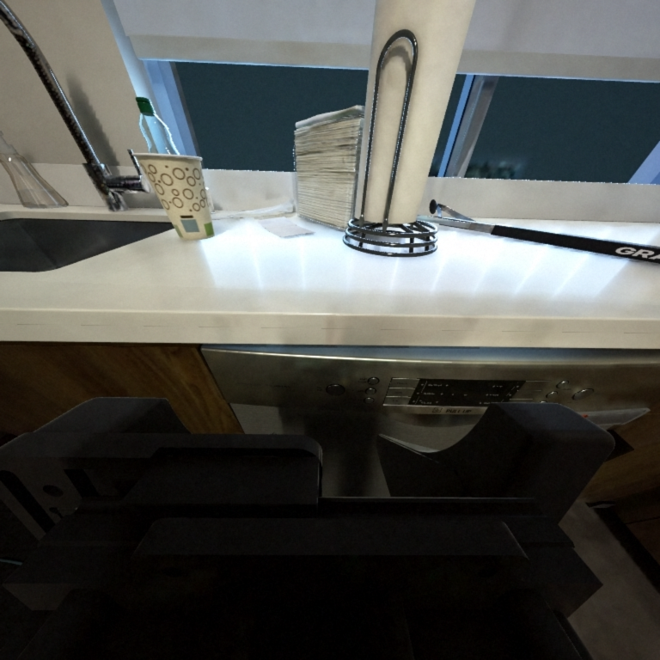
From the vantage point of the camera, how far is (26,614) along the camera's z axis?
53.3 cm

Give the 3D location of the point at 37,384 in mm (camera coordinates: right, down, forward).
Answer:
(-386, 72, 260)

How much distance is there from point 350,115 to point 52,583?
0.512 metres

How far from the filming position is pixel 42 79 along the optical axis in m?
0.415

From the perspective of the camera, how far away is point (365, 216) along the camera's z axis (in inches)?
12.24

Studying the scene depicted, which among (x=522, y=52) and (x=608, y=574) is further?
(x=608, y=574)

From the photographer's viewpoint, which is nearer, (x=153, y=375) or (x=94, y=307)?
(x=94, y=307)

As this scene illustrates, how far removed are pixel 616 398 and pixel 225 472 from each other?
442mm

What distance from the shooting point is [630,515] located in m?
0.632

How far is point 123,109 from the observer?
512 millimetres

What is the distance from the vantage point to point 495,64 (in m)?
0.493

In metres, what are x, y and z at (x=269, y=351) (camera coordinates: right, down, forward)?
(-0.062, 0.022, 0.201)

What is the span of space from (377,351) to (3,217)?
101.8cm

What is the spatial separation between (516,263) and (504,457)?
1.223 ft

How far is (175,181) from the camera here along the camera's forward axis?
0.293 m

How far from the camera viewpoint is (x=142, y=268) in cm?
24.6

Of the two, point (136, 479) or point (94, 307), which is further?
point (94, 307)
